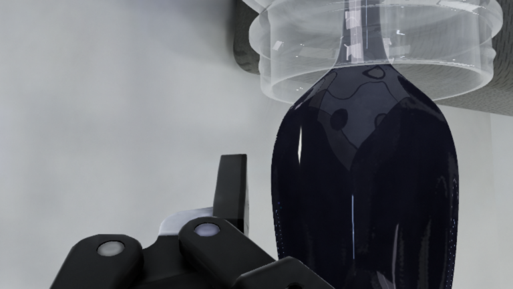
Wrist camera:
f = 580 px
**Question:** Compute the lateral displacement of point [393, 120] from the center of the fingertips.
**Answer:** 0.2 in to the right.

**Question:** In the wrist camera, up or down from the end effector centerline, how far is point [373, 116]?
**Answer:** 0.5 in up.

**Question:** For alignment with point [377, 102], how should the TCP move sideways and vertically in the tool frame?
**Answer:** 0.0 in to the right, then 0.7 in up.

**Question:** How far does the TCP still need to travel forward to reach the level of point [393, 120]?
**Answer:** 0.3 in.

